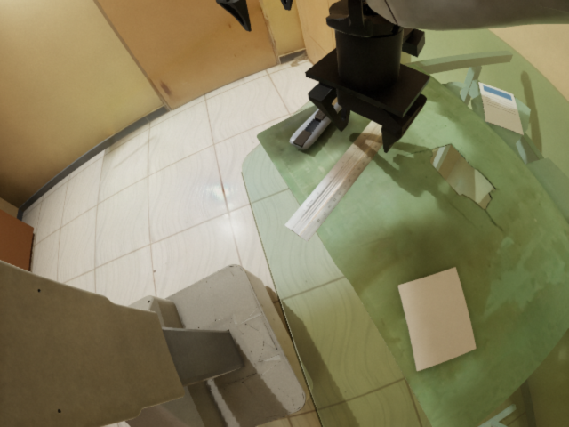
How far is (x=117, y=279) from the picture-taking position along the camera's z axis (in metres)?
1.17

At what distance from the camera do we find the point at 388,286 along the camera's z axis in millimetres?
237

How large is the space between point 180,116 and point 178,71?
0.31 meters

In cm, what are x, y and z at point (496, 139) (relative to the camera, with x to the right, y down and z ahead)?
(29.3, -10.3, 27.3)

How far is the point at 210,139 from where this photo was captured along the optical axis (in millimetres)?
1416

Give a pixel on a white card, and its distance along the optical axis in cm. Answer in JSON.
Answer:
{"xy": [452, 327], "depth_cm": 20.2}

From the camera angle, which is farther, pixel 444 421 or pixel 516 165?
pixel 516 165

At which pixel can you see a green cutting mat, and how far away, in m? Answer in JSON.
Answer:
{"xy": [374, 219], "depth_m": 0.268}

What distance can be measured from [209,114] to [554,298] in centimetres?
170.3

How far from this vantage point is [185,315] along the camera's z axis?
0.78m

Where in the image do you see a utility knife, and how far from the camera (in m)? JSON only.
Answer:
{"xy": [308, 132], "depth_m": 0.319}

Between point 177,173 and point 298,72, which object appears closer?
point 177,173

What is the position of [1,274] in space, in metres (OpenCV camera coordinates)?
(-0.292, 0.063, 0.154)

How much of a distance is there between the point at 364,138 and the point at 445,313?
223 mm

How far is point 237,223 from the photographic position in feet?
3.78

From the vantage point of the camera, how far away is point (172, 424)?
489mm

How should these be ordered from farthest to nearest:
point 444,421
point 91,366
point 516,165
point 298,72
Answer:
1. point 298,72
2. point 516,165
3. point 91,366
4. point 444,421

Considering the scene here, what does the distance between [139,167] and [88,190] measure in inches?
19.96

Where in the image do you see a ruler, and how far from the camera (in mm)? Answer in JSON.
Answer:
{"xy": [319, 197], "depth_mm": 288}

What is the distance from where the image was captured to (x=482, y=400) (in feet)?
0.53

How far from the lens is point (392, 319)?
0.731 ft

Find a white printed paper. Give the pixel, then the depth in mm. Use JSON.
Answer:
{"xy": [503, 108], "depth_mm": 291}
